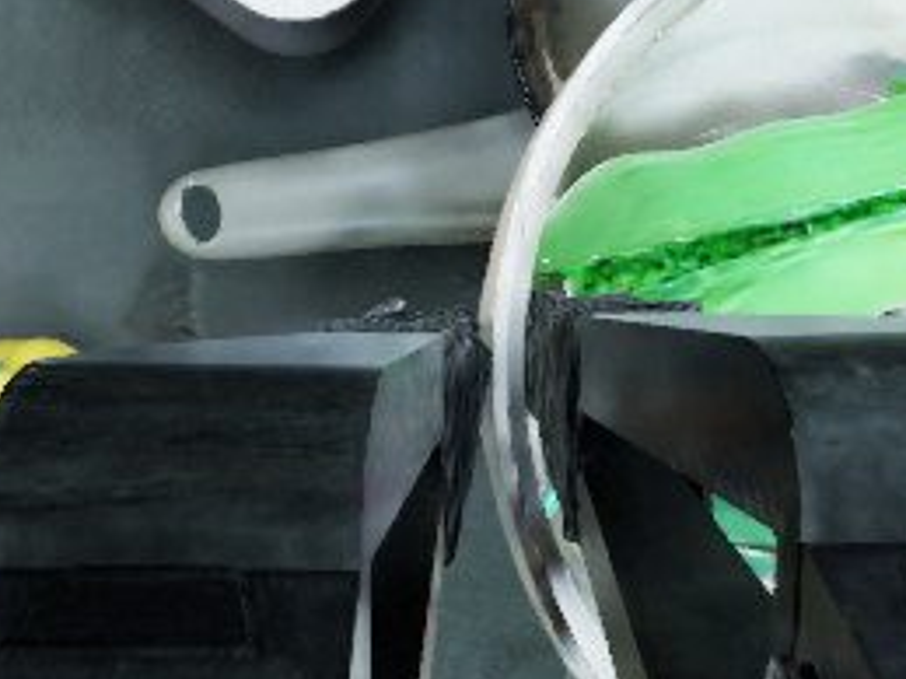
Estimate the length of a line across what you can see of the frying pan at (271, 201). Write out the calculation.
True size ≈ 2.2 cm
Edge pixels: (342, 147), (362, 248)
Apparent size = √((362 − 342)² + (248 − 147)²) = 103 px
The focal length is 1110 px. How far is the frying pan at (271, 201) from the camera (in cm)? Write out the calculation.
Depth = focal length × true size / apparent size = 1110 × 2.2 / 103 = 23.7 cm
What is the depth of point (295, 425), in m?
0.055
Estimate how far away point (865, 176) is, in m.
0.155
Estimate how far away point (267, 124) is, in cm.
26.6
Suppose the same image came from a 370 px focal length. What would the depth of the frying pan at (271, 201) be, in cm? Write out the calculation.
Depth = focal length × true size / apparent size = 370 × 2.2 / 103 = 7.9 cm
